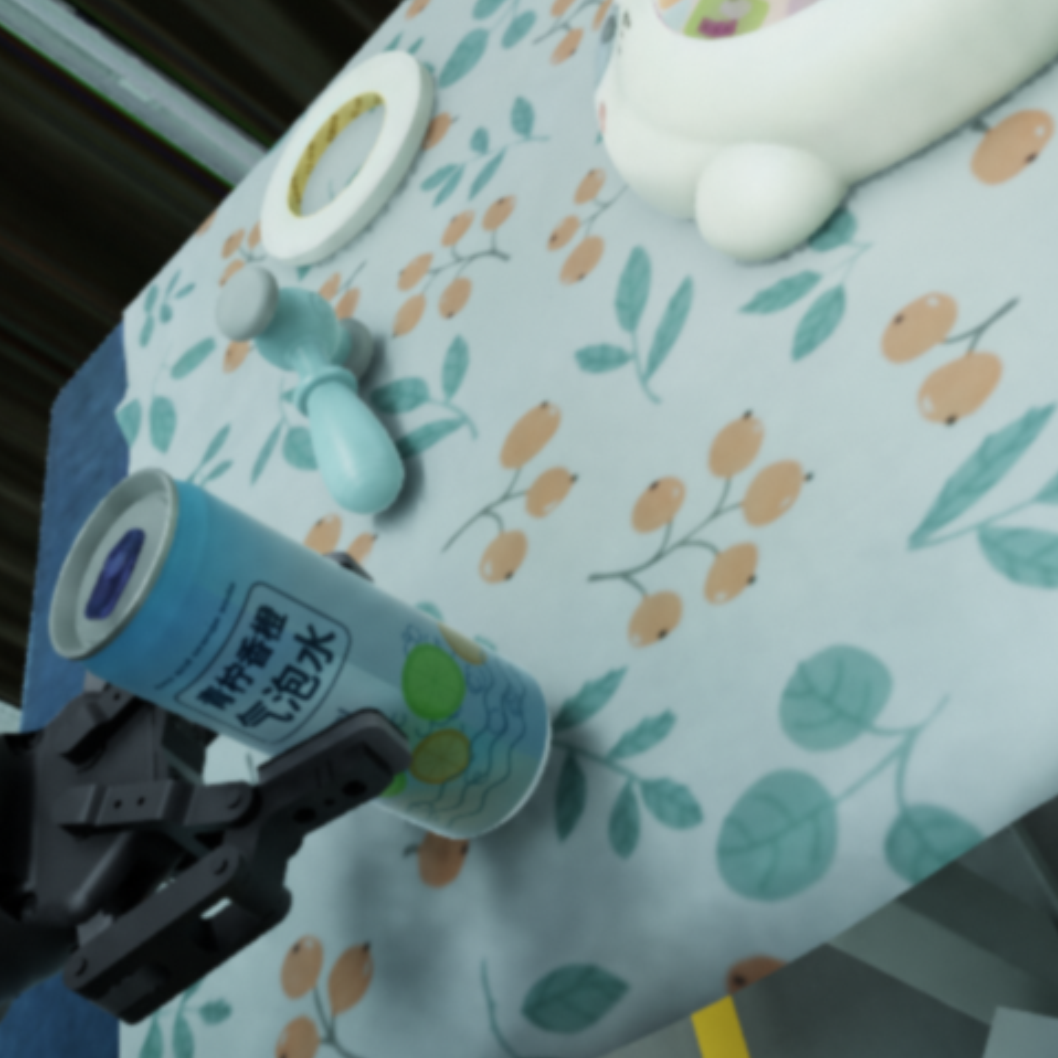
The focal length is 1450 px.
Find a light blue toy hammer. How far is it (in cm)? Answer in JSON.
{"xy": [299, 314], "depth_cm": 62.9}
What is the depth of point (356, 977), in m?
0.474
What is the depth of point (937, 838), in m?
0.344
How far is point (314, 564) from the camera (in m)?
0.391
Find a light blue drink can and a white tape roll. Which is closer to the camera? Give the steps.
Light blue drink can: pixel (160, 542), depth ≈ 36.9 cm
White tape roll: pixel (387, 85), depth ≈ 76.6 cm
Compare the depths: 36.9 < 76.6
Answer: light blue drink can
